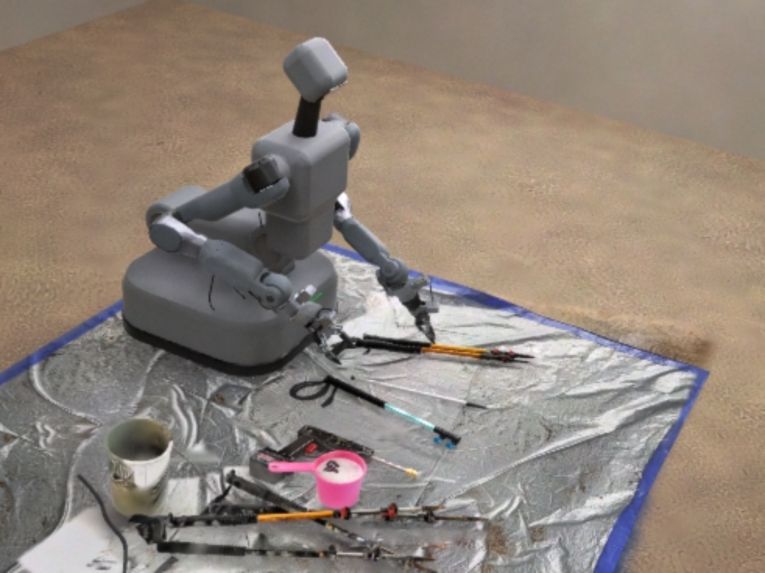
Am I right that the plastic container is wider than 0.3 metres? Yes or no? No.
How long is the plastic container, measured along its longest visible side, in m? 0.25 metres.
